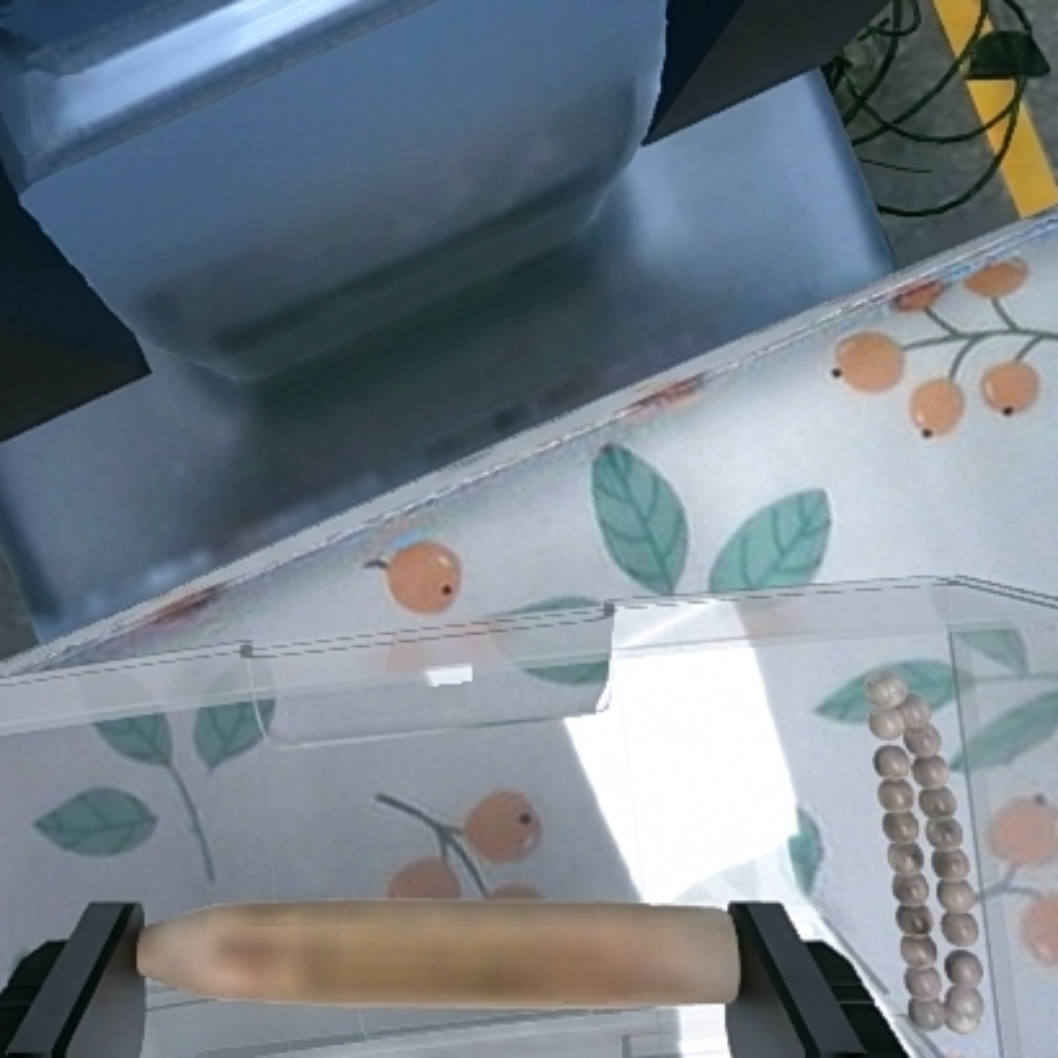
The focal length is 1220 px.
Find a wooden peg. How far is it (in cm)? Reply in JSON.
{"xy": [494, 932], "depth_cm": 16.4}
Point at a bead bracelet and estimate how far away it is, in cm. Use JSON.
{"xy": [919, 979], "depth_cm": 22.5}
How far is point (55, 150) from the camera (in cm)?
42.5
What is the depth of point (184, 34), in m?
0.42
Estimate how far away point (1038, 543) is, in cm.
36.7
